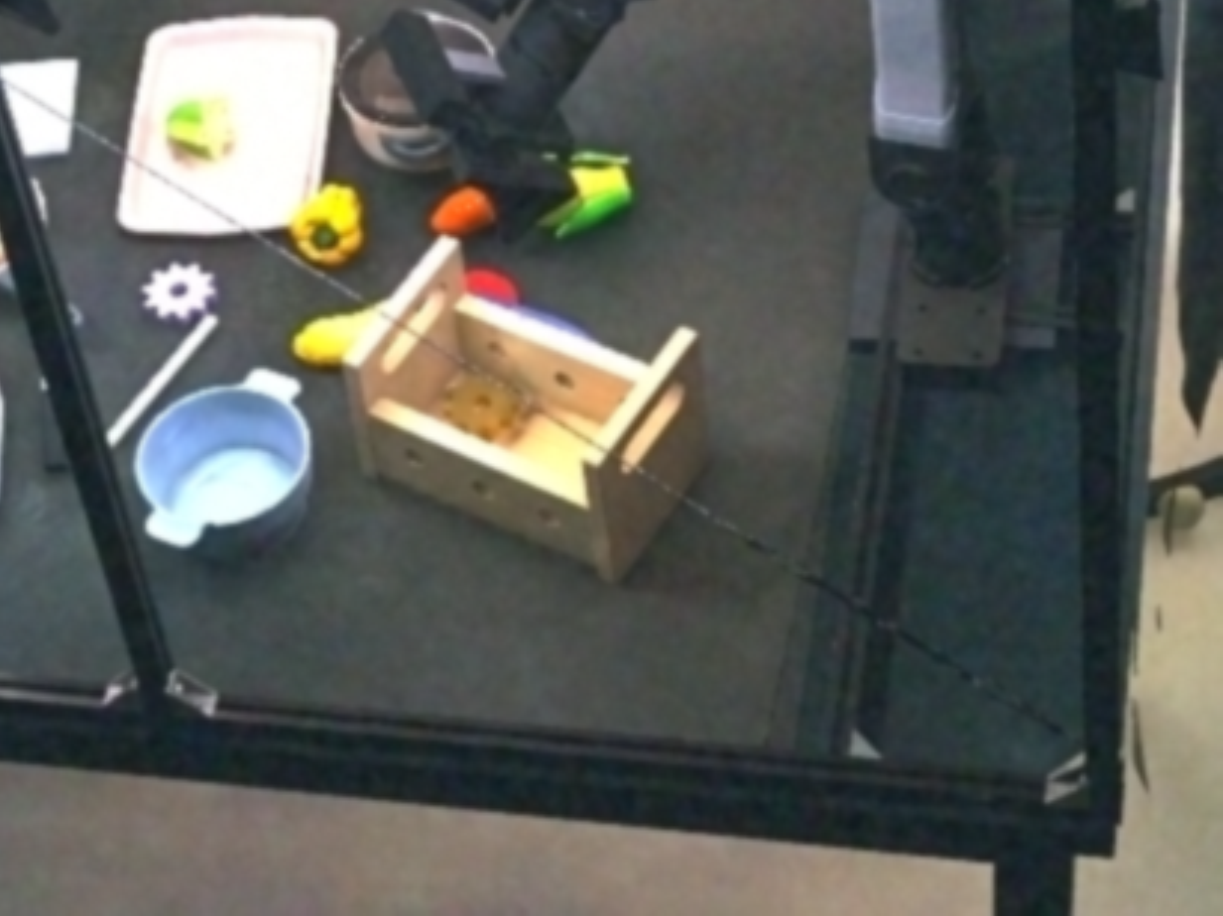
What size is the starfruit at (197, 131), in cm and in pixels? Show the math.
Real size ≈ 5.1 cm
Edge pixels: (170, 135), (235, 128)
Apparent size = √((235 - 170)² + (135 - 128)²) = 65 px
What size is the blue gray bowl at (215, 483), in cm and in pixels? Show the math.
Real size ≈ 12.4 cm
Edge pixels: (209, 389), (243, 561)
Apparent size = √((243 - 209)² + (561 - 389)²) = 175 px
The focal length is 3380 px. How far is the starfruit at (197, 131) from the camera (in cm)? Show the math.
Depth = focal length · real size / apparent size = 3380 · 5.1 / 65 = 265.2 cm
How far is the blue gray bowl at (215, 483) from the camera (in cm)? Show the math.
Depth = focal length · real size / apparent size = 3380 · 12.4 / 175 = 239.5 cm
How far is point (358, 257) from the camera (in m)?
2.46
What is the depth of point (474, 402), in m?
2.33
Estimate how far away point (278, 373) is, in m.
2.39
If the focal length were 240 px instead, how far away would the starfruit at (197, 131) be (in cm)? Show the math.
Depth = focal length · real size / apparent size = 240 · 5.1 / 65 = 18.8 cm
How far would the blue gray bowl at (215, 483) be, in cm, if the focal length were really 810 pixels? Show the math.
Depth = focal length · real size / apparent size = 810 · 12.4 / 175 = 57.4 cm
